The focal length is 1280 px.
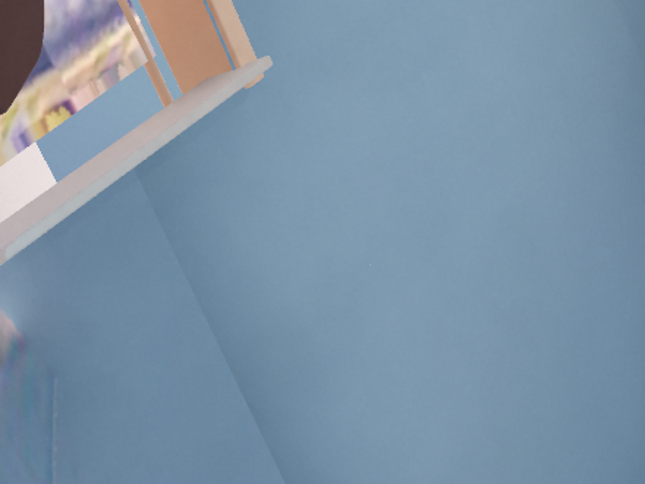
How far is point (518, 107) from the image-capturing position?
4.845 feet

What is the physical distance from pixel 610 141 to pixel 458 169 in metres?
0.373

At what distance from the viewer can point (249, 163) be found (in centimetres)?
111.8

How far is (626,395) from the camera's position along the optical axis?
5.388ft

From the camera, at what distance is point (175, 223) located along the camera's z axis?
1045mm

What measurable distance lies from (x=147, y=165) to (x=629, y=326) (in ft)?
2.794

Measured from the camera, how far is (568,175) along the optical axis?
155.9 centimetres

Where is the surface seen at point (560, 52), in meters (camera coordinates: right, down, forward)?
(0.295, -0.235, 1.568)

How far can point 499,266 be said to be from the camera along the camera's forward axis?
1421mm

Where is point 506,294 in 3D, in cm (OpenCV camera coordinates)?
(20.6, 5.9, 142.9)

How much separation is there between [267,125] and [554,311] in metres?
0.527

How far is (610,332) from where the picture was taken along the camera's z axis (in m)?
1.619

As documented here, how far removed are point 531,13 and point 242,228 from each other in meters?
0.582

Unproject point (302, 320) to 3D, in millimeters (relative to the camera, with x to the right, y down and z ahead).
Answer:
(-17, 70, 1158)

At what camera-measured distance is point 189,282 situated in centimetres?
105.4

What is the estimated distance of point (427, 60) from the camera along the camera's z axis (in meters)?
1.338
